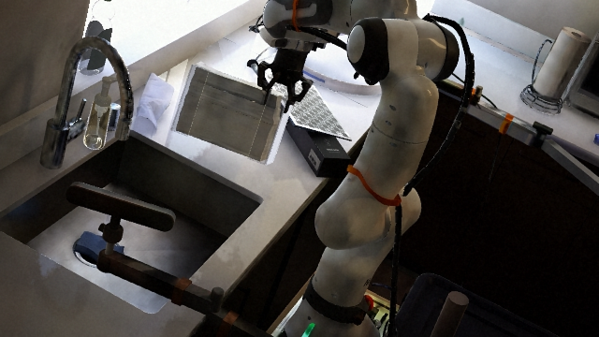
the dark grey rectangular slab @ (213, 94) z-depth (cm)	224
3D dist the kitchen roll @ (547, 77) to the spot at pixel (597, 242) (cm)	64
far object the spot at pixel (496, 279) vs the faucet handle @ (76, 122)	spot at pixel (496, 279)
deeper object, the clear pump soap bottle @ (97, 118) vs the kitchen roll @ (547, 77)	kitchen roll
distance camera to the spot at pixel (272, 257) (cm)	241
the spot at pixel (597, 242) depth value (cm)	331
